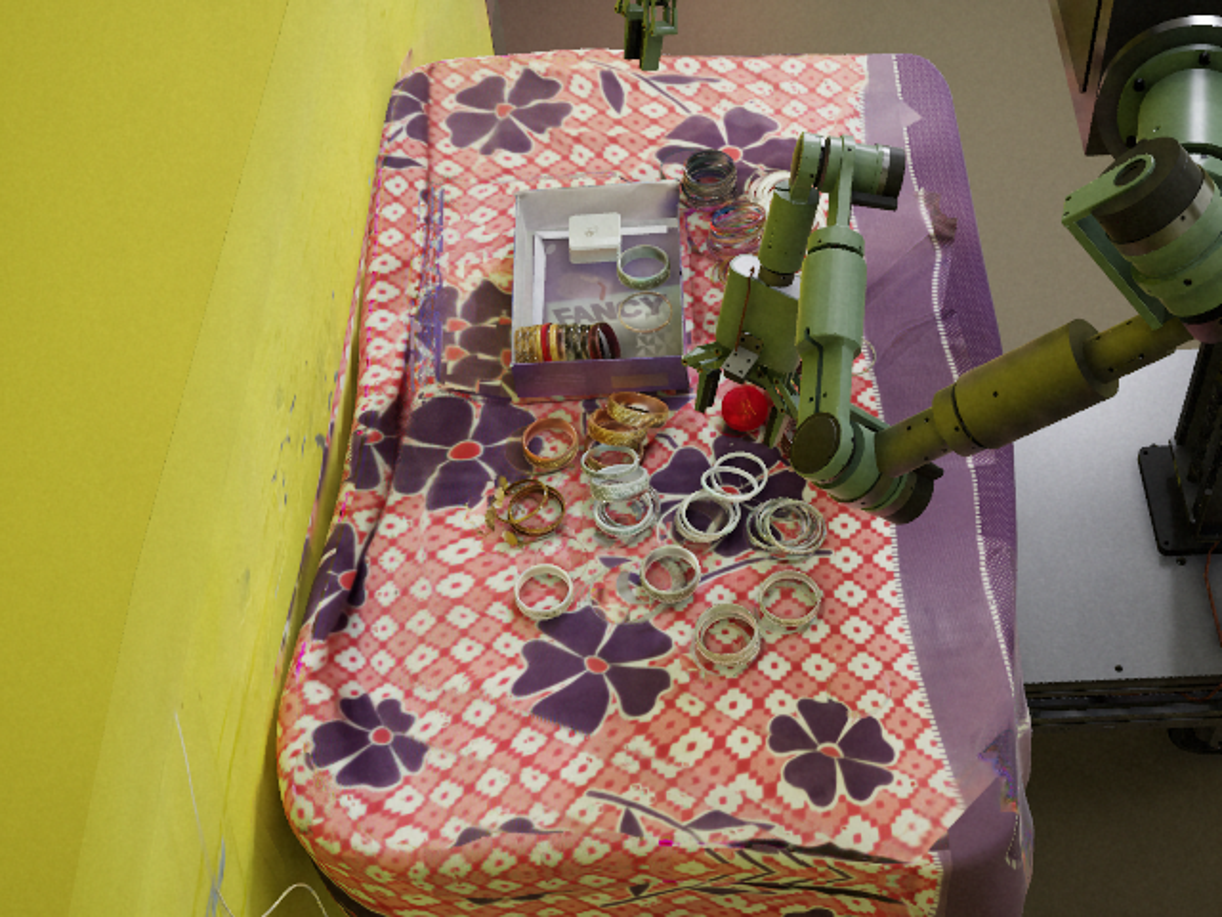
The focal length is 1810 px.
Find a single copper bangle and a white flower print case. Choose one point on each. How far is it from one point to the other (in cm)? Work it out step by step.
Single copper bangle: at (531, 432), depth ≈ 210.0 cm
White flower print case: at (583, 247), depth ≈ 223.8 cm
Difference across the image ≈ 23.8 cm
Depth difference = 223.8 − 210.0 = 13.8 cm
Distance = √(difference across the image² + depth difference²) = √(23.8² + 13.8²) = 27.5 cm
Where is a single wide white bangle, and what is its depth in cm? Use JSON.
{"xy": [535, 616], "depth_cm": 194.9}
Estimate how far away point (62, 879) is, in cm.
132.7
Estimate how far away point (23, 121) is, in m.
1.292
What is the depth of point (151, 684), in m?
1.549
